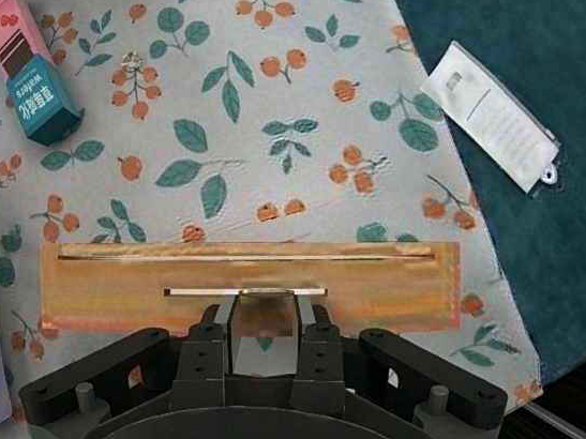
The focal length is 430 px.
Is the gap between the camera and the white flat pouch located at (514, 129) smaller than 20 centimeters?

no

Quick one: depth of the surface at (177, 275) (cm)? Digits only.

19.8

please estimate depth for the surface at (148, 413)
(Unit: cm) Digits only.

9.1

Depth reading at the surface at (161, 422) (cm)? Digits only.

5.2

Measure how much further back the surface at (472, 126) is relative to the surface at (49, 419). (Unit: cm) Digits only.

34.4

